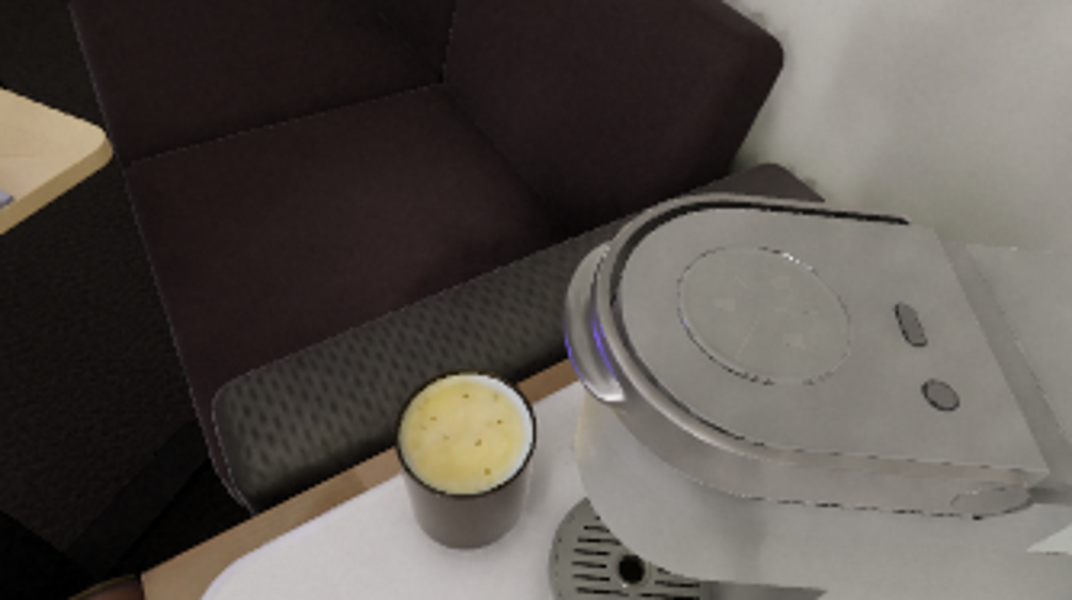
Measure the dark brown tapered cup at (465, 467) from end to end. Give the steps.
Actual span ~ 12.0 cm
Edges: (465, 369), (465, 551)
Span in the image = 551 - 369 = 182 px
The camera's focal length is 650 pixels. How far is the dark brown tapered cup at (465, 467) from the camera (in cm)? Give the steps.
Depth = focal length * actual span / span in the image = 650 * 12.0 / 182 = 42.9 cm
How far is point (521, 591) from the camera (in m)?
0.432
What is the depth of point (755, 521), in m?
0.213
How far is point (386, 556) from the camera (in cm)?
43.9
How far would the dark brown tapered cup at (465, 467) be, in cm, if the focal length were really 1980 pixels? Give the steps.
Depth = focal length * actual span / span in the image = 1980 * 12.0 / 182 = 130.5 cm
